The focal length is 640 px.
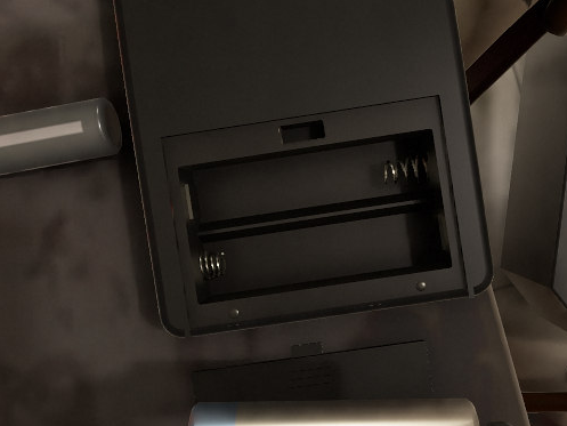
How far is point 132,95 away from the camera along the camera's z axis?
142mm

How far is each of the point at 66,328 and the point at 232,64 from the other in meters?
0.083

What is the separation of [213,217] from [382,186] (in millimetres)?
42

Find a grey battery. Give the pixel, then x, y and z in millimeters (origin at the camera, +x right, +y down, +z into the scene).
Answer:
(51,139), at (-55, -17, 154)

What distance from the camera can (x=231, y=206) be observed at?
0.157m

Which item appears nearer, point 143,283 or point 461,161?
point 461,161

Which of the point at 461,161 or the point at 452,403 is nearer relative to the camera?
the point at 452,403

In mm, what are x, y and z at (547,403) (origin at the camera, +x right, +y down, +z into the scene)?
(323, 233, 760)

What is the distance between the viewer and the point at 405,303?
0.452ft

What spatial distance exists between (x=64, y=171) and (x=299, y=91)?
0.069m

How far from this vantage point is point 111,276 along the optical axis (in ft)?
0.552

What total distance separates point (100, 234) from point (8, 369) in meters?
0.043

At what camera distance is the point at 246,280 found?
0.515 feet

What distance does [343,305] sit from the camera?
14.0cm

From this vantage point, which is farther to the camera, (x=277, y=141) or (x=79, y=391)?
(x=79, y=391)

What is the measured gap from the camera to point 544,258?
27.52 inches

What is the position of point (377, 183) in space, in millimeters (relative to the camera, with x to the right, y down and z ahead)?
(23, -7, 155)

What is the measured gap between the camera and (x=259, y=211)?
0.514 feet
